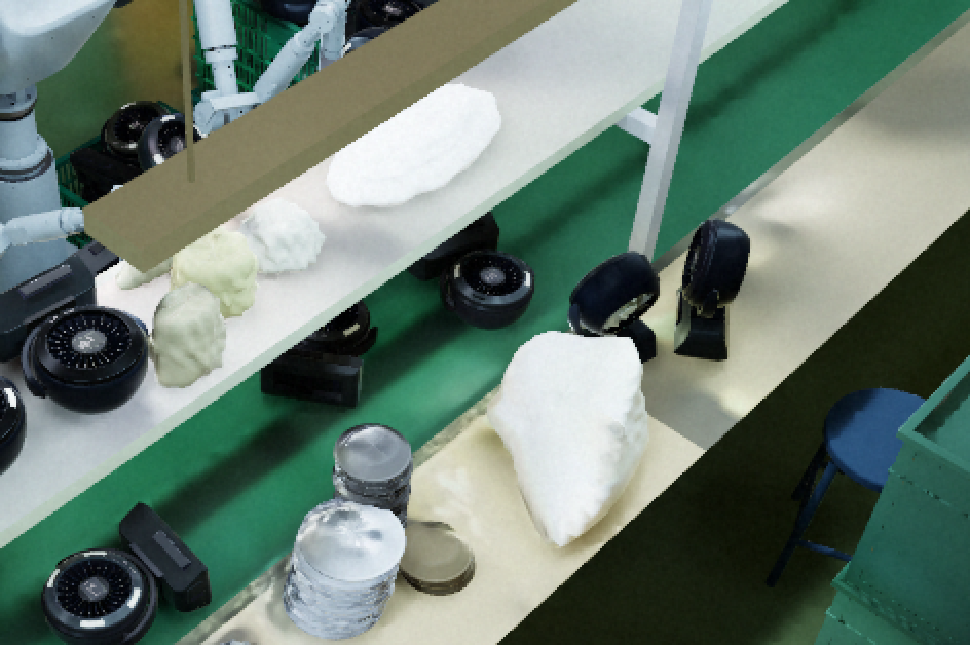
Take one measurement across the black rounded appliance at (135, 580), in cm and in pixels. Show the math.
Physical span ~ 27.0 cm
Endpoints: (59, 638), (185, 544)
Span in the image = sqrt((185 - 59)**2 + (638 - 544)**2) = 157 px
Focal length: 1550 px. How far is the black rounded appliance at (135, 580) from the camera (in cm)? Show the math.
Distance = focal length * physical span / span in the image = 1550 * 27.0 / 157 = 266.6 cm
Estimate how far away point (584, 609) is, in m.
3.714
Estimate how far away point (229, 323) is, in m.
2.614
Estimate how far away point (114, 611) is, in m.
2.672
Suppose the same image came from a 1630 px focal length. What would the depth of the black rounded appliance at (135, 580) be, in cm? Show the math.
Distance = focal length * physical span / span in the image = 1630 * 27.0 / 157 = 280.3 cm
